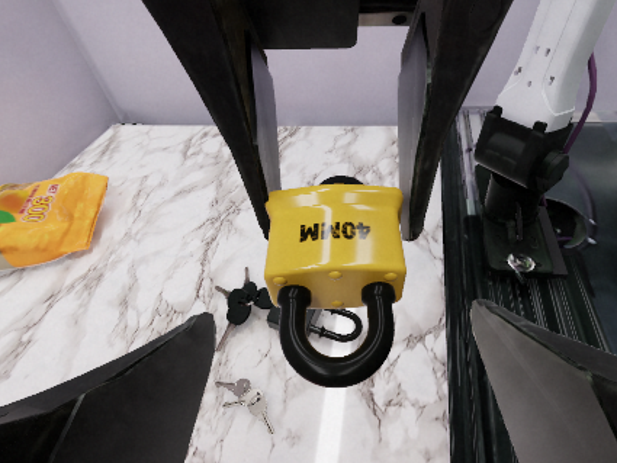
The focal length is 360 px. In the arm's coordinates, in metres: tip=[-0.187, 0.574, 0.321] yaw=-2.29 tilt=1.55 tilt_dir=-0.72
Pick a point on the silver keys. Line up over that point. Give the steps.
Silver keys: at (257, 408)
Going straight down, the gripper lands at: (370, 456)
Gap right in the picture ≈ -0.106 m
Gap up in the picture ≈ 0.043 m
Picture right, in the arm's axes = (cos(yaw), sin(yaw)) = (cos(-2.29), sin(-2.29)) = (-0.659, -0.752)
Picture up, in the arm's axes = (-sin(yaw), cos(yaw)) = (0.752, -0.659)
Move = gap right × picture right + gap up × picture up = -0.106 × (-0.659, -0.752) + 0.043 × (0.752, -0.659) = (0.102, 0.051) m
New position = tip + move = (-0.187, 0.574) + (0.102, 0.051) = (-0.085, 0.625) m
Distance to move = √(0.102² + 0.051²) = 0.114 m
Already lined up (within 0.02 m)? 0.114 ≥ 0.02, so no
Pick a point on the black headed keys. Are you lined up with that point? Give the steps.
Black headed keys: at (244, 295)
Going straight down, the gripper lands at: (370, 456)
Gap right in the picture ≈ -0.136 m
Gap up in the picture ≈ 0.163 m
Picture right, in the arm's axes = (cos(yaw), sin(yaw)) = (cos(-2.29), sin(-2.29)) = (-0.659, -0.752)
Picture up, in the arm's axes = (-sin(yaw), cos(yaw)) = (0.752, -0.659)
Move = gap right × picture right + gap up × picture up = -0.136 × (-0.659, -0.752) + 0.163 × (0.752, -0.659) = (0.212, -0.005) m
New position = tip + move = (-0.187, 0.574) + (0.212, -0.005) = (0.025, 0.569) m
Distance to move = √(0.212² + (-0.005)²) = 0.212 m
Lined up (within 0.02 m)? 0.212 ≥ 0.02, so no
